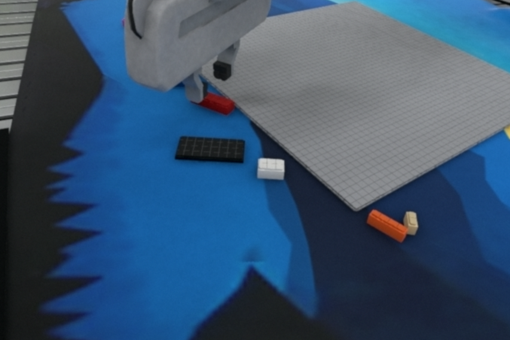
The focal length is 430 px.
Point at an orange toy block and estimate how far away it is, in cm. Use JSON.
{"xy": [375, 219], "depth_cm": 35.4}
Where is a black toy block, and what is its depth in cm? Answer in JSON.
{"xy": [194, 146], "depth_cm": 41.1}
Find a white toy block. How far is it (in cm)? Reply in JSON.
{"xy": [271, 167], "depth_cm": 38.9}
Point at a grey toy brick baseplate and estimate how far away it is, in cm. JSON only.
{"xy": [365, 136], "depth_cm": 45.4}
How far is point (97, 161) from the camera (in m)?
0.391
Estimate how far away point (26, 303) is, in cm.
27.8
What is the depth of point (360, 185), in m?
0.393
